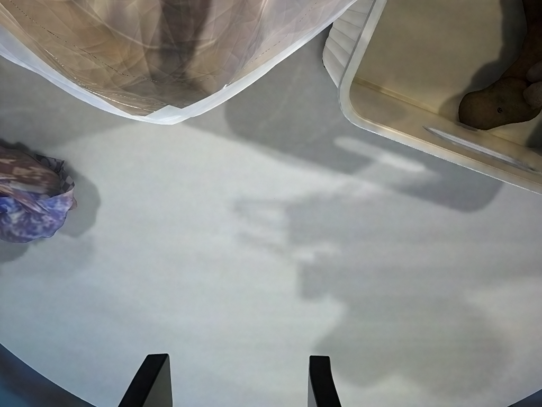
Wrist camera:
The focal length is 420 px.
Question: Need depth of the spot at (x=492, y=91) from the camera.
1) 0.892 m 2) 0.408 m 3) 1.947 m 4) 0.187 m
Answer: 2

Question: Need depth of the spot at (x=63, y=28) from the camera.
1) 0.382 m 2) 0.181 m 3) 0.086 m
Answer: 1

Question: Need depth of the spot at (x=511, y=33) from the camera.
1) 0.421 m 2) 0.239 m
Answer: 1

